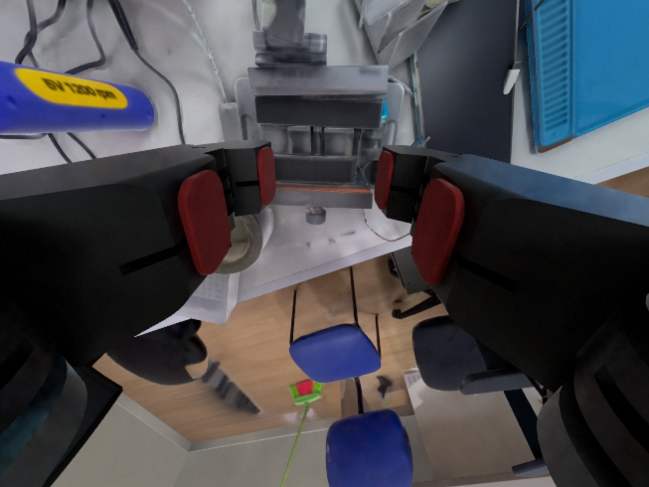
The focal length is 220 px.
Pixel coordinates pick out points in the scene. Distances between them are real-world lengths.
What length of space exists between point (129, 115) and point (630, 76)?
453 millimetres

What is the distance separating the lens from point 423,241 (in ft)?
0.270

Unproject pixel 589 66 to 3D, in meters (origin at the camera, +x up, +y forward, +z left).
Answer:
(0.158, 0.191, -0.233)

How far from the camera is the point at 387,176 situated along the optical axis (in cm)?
12.6

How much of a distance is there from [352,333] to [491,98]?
1.036m

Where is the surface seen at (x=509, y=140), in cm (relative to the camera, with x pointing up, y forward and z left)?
(10.3, 21.7, -18.2)

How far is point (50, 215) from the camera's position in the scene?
41 mm

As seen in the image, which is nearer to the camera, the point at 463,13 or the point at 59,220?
the point at 59,220

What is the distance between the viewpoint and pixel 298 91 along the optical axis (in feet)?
0.508

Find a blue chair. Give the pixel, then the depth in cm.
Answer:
(358, 454), 105.2 cm

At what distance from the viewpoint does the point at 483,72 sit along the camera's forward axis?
192mm

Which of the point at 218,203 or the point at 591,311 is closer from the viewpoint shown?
the point at 591,311

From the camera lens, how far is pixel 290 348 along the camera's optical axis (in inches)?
45.12

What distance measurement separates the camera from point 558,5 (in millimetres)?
169

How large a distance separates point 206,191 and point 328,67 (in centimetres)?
13.7

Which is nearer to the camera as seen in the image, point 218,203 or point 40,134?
point 218,203

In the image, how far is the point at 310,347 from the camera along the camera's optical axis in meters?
1.128

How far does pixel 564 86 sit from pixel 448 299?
0.889 feet
